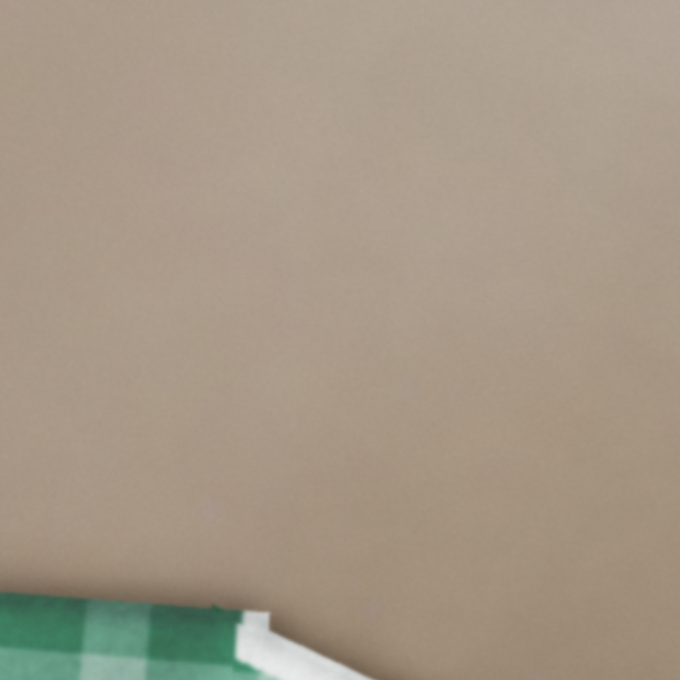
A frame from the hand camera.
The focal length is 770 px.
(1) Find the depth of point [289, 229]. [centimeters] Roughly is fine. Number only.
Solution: 18
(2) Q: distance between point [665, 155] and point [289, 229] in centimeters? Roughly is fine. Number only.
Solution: 9
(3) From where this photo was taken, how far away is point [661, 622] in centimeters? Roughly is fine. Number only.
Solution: 17
